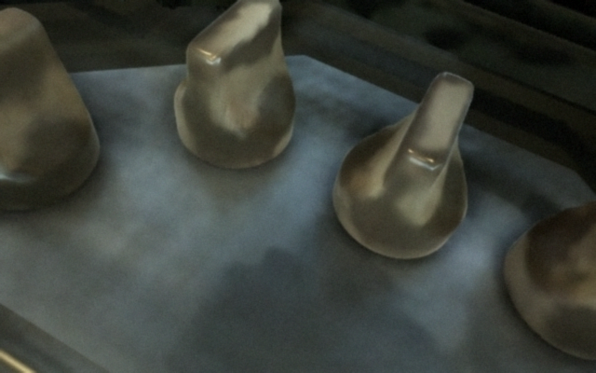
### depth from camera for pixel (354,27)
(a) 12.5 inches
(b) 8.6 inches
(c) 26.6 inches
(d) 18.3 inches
b

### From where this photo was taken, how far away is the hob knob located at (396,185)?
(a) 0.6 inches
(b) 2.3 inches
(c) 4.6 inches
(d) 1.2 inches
c

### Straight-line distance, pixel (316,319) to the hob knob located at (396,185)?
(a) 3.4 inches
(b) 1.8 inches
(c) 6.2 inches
b

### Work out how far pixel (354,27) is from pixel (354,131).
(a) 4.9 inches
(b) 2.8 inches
b

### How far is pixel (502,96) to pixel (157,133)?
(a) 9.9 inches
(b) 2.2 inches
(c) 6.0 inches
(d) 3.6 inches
c

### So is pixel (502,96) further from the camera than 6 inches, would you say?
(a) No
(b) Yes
b

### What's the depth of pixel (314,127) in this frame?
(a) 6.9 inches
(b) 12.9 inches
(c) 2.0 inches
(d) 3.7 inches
a

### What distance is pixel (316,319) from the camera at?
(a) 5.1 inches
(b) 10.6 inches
a

